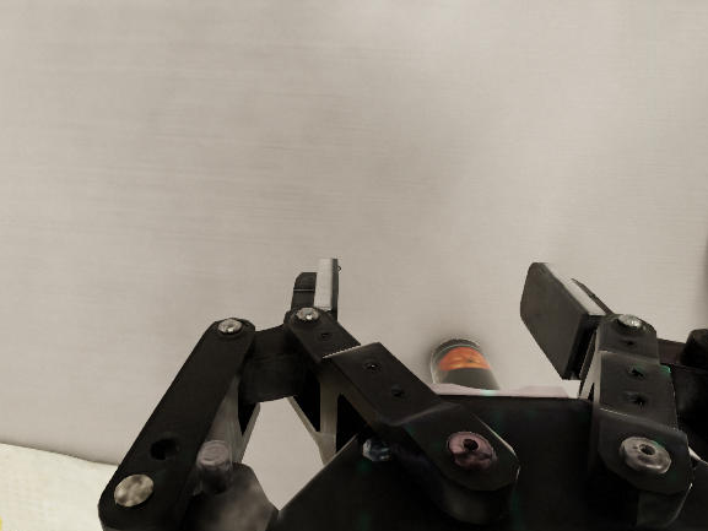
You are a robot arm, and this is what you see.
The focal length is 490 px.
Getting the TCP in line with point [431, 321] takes 3.8 cm right and 10.5 cm down.
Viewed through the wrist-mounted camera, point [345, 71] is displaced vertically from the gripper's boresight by 5.6 cm up.
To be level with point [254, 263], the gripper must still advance 16.2 cm.
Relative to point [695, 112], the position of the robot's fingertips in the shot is lower.
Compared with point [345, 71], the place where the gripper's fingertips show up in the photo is lower.
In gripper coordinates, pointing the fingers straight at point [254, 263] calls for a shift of 8.9 cm left and 6.8 cm down.
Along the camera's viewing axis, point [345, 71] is 29.9 cm out.
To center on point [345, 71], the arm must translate left.
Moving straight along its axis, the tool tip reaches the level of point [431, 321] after 14.6 cm.
